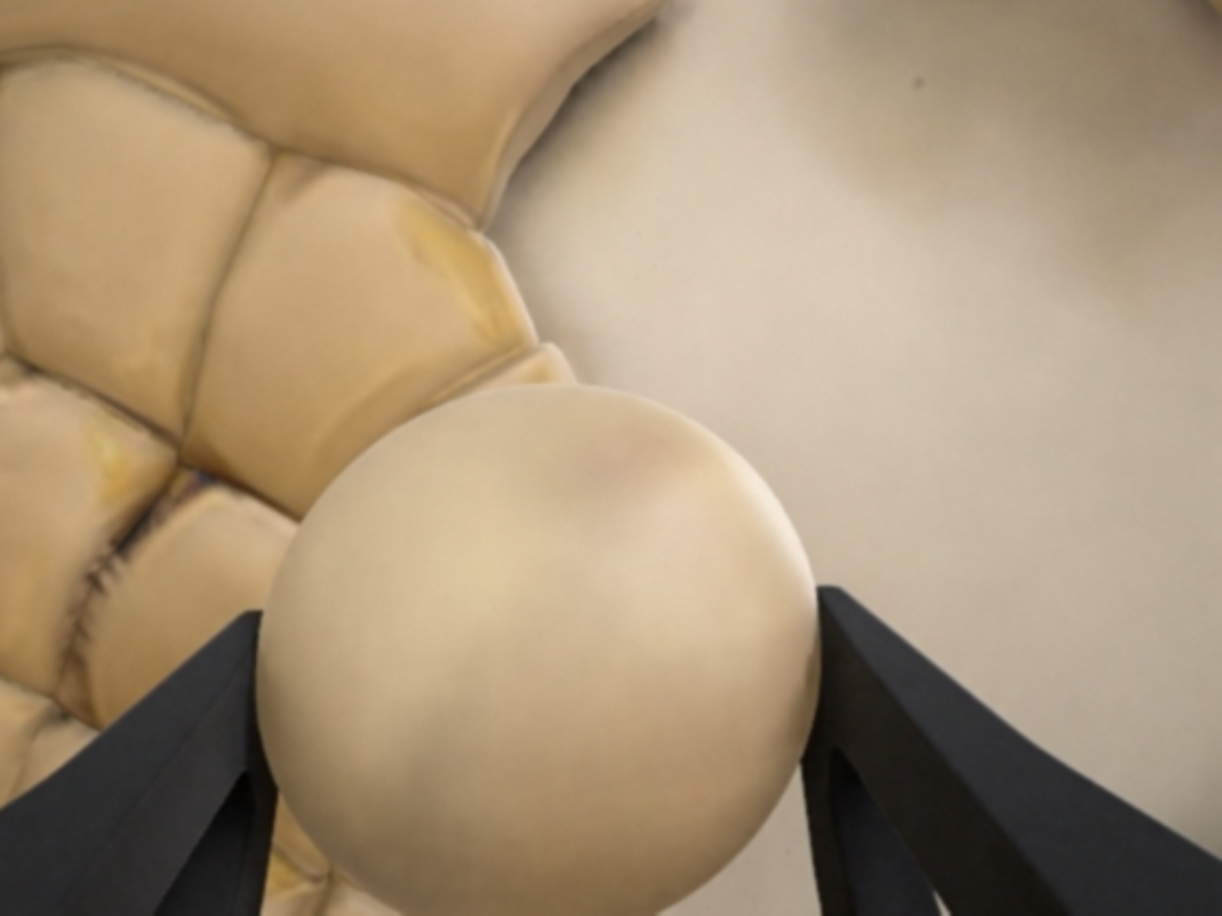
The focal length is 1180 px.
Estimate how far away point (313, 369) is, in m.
0.177
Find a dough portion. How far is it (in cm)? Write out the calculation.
Pixel: (123, 195)
Endpoints: (49, 372), (142, 82)
Size in the image = √((142 − 49)² + (372 − 82)²) = 305 px
Actual size ≈ 4.6 cm
Depth = focal length × actual size ÷ size in the image = 1180 × 4.6 ÷ 305 = 17.8 cm
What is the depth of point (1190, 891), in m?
0.062
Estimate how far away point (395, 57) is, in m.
0.178
